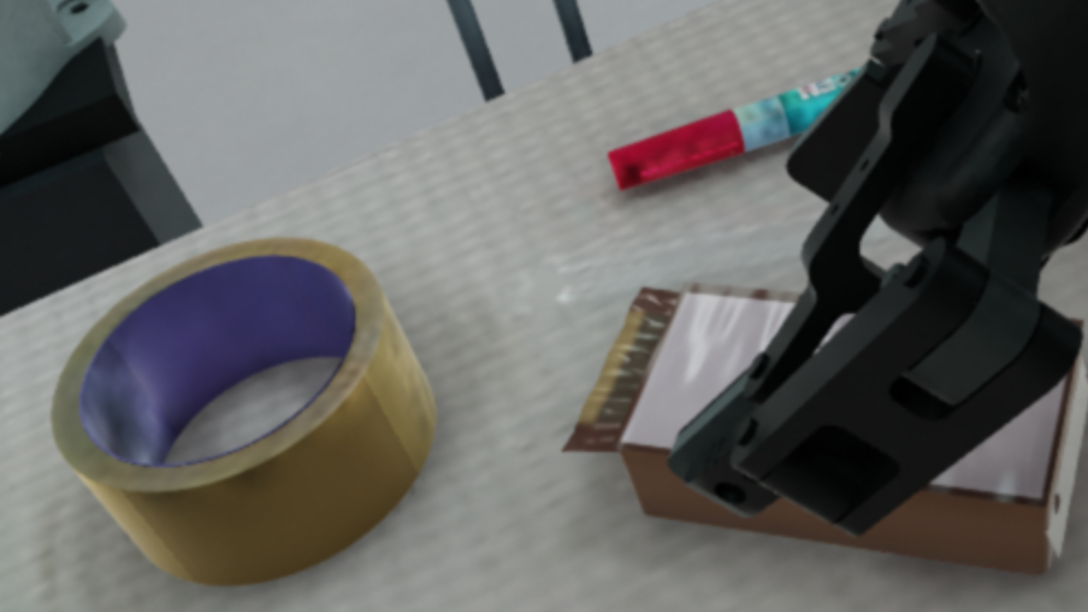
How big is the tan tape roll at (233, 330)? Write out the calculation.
Real size ~ 8.6 cm
Edges: (94, 493), (403, 334)
Size in pixels = sqrt((403 - 94)**2 + (493 - 334)**2) = 348 px
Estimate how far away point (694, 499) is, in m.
0.36
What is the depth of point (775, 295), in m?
0.38
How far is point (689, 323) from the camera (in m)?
0.38
